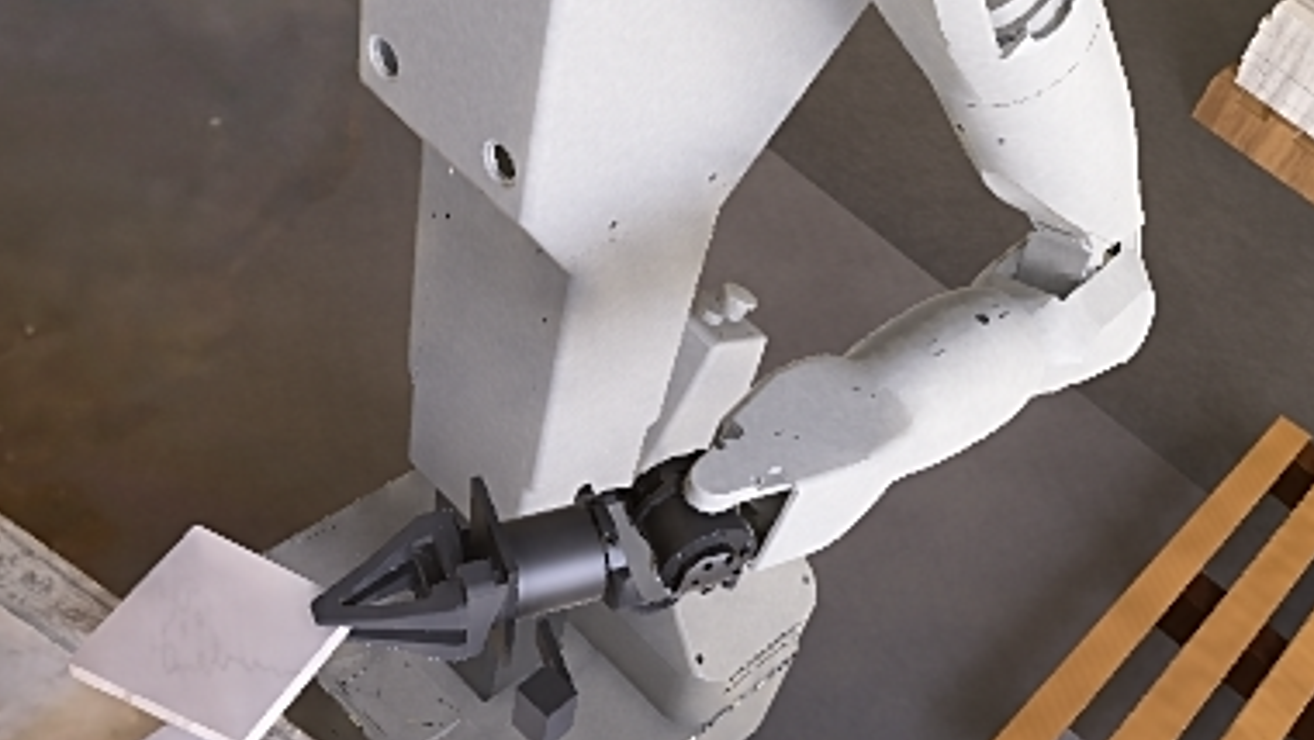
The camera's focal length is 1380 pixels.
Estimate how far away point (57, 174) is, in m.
2.194
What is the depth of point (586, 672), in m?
1.631
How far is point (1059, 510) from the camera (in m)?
2.342
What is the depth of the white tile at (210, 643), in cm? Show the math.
Real size ≈ 10.0 cm
Edges: (152, 713), (277, 563)
Apparent size = √((277 − 152)² + (713 − 563)²) = 195 px
Depth = focal length × real size / apparent size = 1380 × 10.0 / 195 = 70.8 cm
